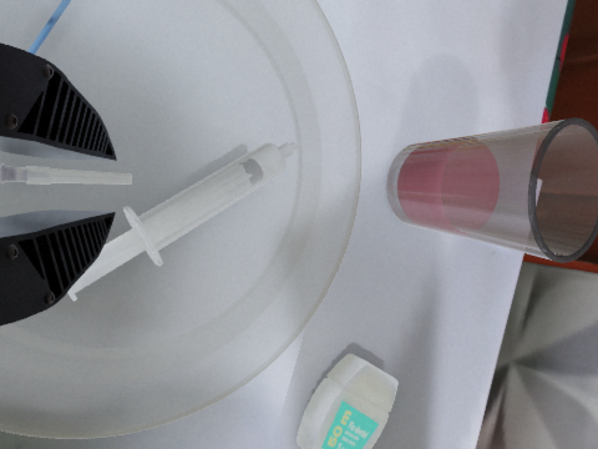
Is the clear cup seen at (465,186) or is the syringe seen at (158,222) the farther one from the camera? clear cup
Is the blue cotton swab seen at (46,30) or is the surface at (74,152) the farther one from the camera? blue cotton swab seen at (46,30)
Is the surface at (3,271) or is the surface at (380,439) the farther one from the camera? surface at (380,439)
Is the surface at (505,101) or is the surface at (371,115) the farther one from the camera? surface at (505,101)
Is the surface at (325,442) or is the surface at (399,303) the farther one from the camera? surface at (399,303)
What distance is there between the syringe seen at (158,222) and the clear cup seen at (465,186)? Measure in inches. 5.9
